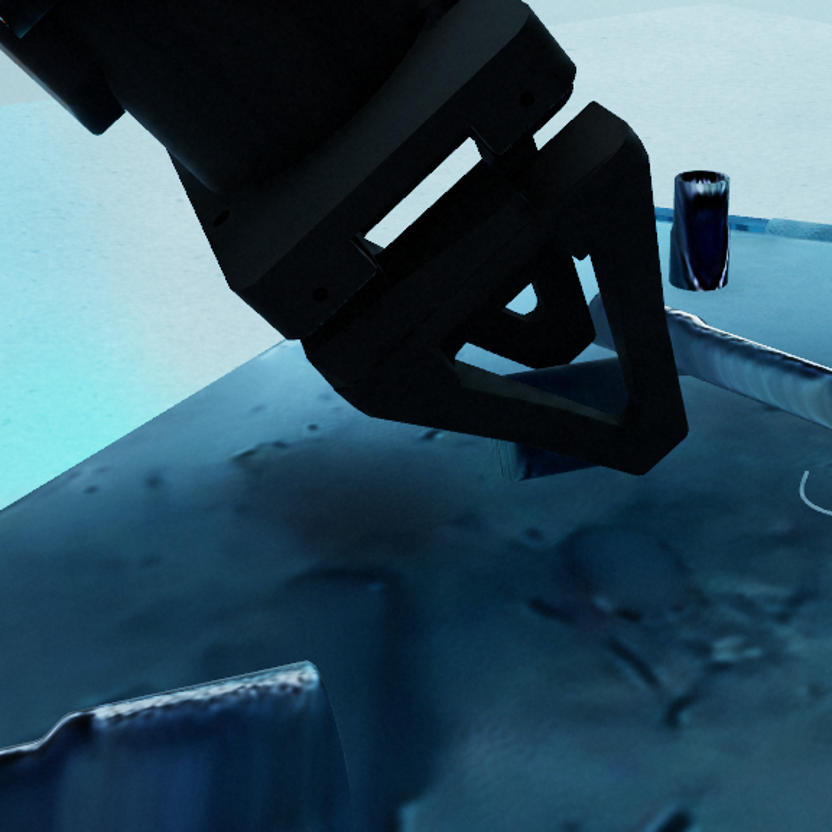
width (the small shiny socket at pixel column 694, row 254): 17mm.
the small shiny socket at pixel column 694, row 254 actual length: 36mm.
